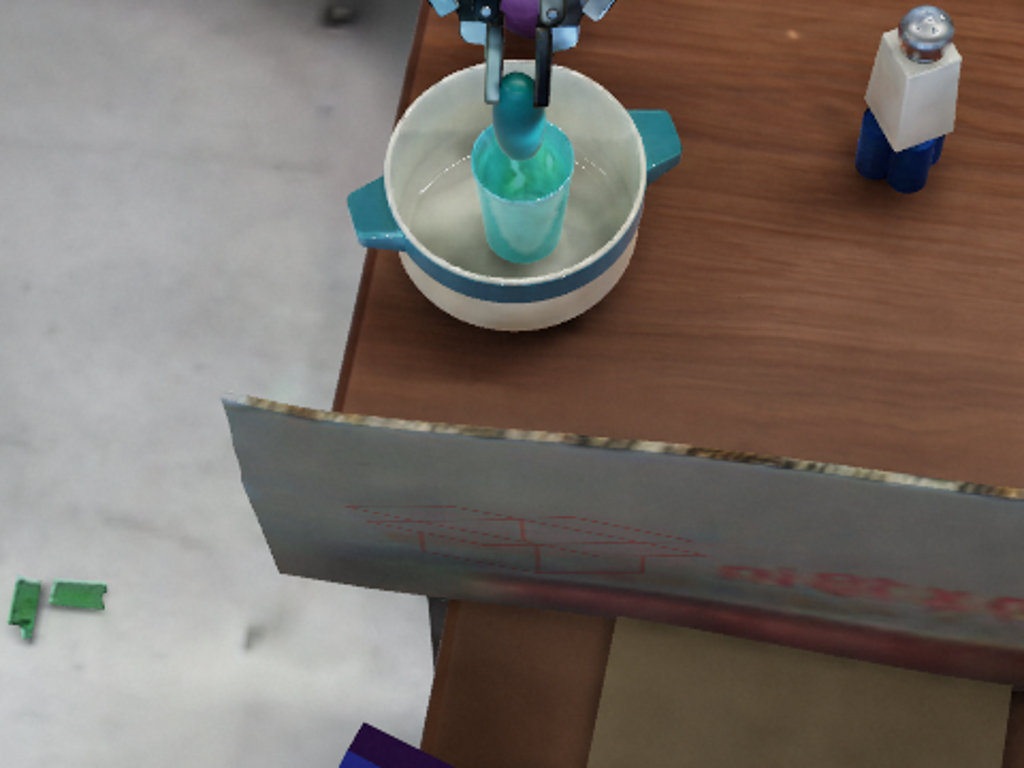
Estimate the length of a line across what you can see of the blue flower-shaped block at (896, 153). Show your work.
True size: about 3.7 cm
Opposite edges: (858, 140), (930, 166)
Apparent size = sqrt((930 - 858)^2 + (166 - 140)^2) = 77 px
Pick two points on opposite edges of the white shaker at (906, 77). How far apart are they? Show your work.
True size: about 4.1 cm
Opposite edges: (872, 74), (957, 83)
Apparent size = sqrt((957 - 872)^2 + (83 - 74)^2) = 85 px
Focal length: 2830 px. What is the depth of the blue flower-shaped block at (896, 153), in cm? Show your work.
Distance = focal length * true size / apparent size = 2830 * 3.7 / 77 = 136.0 cm
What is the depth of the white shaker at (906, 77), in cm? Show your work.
Distance = focal length * true size / apparent size = 2830 * 4.1 / 85 = 136.5 cm
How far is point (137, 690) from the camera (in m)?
2.11
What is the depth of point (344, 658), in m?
2.11
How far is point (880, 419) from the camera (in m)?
1.33
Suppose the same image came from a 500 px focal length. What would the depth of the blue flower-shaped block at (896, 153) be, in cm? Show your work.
Distance = focal length * true size / apparent size = 500 * 3.7 / 77 = 24.0 cm
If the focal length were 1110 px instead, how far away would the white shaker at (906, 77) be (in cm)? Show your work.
Distance = focal length * true size / apparent size = 1110 * 4.1 / 85 = 53.5 cm
